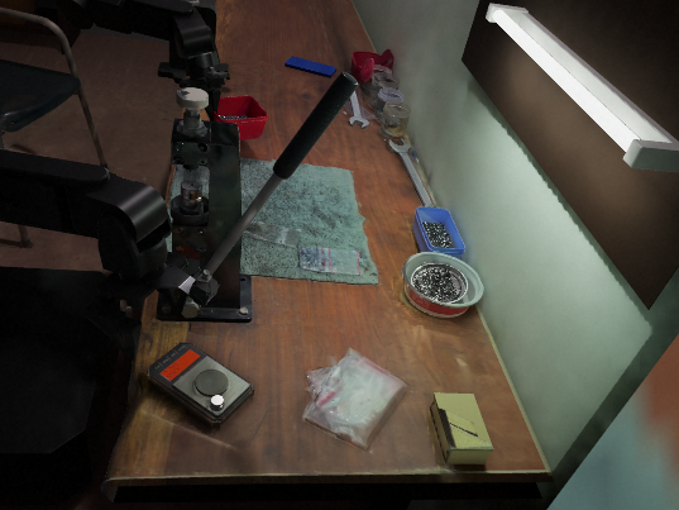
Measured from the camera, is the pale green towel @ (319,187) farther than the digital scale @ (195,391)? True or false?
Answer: True.
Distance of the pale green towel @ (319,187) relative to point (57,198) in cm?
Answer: Approximately 69.0 cm.
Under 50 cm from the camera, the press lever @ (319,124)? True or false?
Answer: False.
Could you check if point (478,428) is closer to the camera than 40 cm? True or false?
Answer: False.
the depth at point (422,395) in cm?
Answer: Approximately 90.7 cm.
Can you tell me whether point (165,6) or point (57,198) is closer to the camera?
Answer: Point (57,198).
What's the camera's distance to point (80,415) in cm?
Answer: Approximately 135.1 cm.
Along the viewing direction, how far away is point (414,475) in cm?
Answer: Approximately 79.7 cm.
